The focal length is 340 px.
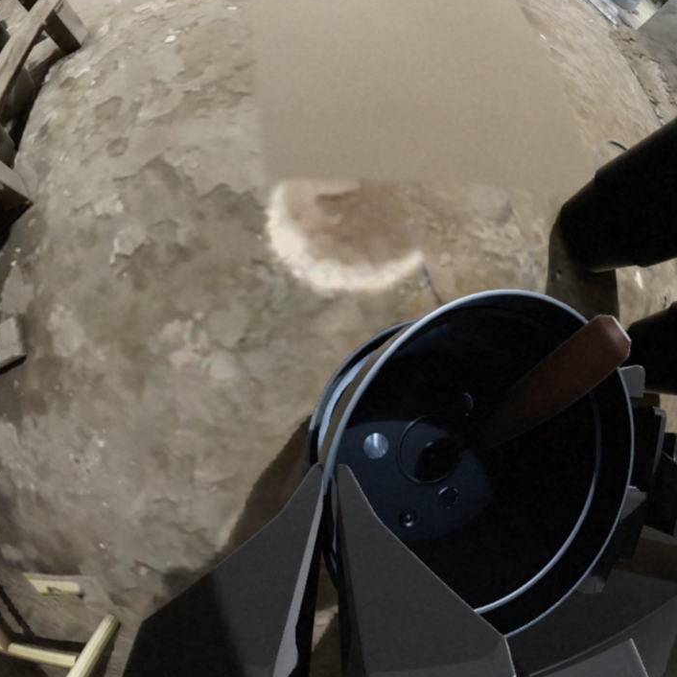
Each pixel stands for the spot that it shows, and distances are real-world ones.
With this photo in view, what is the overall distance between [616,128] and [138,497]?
1.00 meters

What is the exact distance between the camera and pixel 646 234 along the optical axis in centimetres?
25.0

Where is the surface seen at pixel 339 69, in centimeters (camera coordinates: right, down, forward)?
(0.2, -37.5, 37.3)

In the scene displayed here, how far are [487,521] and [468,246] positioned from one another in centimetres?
30.0

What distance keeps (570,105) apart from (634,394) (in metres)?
0.59

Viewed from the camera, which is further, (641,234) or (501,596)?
(641,234)

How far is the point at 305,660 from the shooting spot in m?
0.06

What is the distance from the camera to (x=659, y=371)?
1.025ft

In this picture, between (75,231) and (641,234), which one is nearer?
(641,234)

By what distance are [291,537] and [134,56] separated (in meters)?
0.66

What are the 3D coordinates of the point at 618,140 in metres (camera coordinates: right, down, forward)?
(0.548, -0.400, 0.431)

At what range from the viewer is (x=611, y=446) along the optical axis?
12.1 cm

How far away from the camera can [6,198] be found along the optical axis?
27.9 cm

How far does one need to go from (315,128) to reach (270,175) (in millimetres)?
86

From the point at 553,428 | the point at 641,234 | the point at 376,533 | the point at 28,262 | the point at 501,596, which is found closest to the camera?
the point at 376,533

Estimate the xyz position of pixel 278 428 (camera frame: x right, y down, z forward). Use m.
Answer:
(-0.061, 0.090, 0.333)

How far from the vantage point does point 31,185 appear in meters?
0.32

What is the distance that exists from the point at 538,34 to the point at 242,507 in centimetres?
100.6

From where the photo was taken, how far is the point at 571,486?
0.446 ft

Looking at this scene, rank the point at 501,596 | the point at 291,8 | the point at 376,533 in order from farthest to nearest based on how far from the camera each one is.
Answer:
1. the point at 291,8
2. the point at 501,596
3. the point at 376,533

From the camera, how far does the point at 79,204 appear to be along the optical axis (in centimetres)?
32.5

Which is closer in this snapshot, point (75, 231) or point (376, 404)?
point (376, 404)

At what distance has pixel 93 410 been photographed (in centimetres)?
31.2
